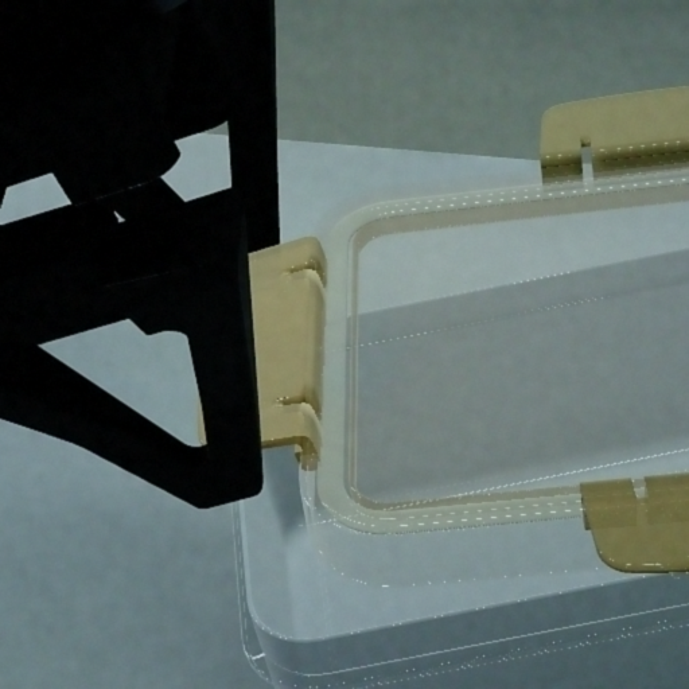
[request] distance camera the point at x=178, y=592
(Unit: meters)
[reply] 0.475 meters.
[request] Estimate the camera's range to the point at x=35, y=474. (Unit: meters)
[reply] 0.521 meters.
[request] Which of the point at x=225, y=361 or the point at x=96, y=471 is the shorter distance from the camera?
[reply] The point at x=225, y=361.
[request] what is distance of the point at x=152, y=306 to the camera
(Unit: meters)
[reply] 0.285 meters.
